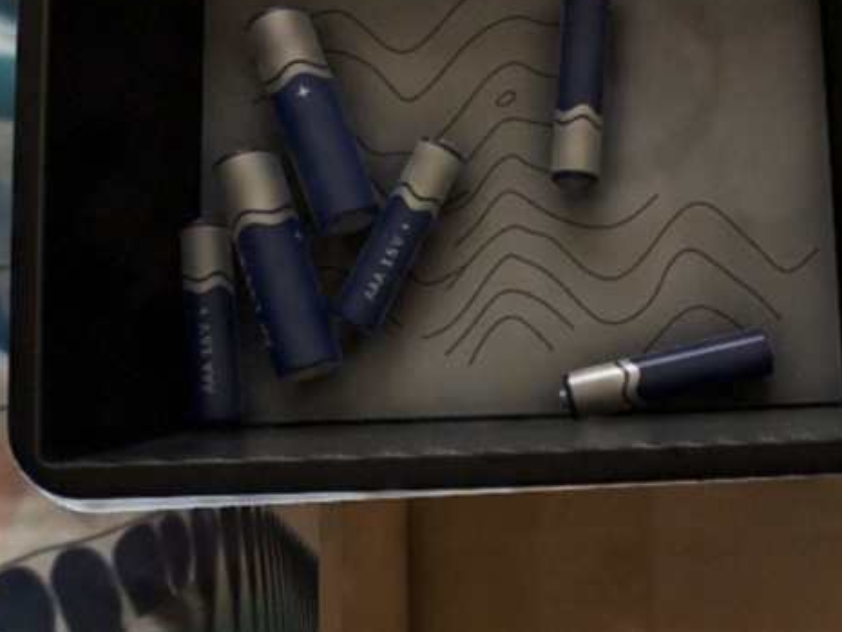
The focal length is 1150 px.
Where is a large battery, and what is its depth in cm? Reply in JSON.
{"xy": [297, 57], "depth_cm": 24.3}
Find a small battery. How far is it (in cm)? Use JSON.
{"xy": [428, 183], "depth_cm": 24.2}
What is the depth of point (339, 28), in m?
0.258
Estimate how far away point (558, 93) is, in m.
0.245
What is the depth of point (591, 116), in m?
0.242
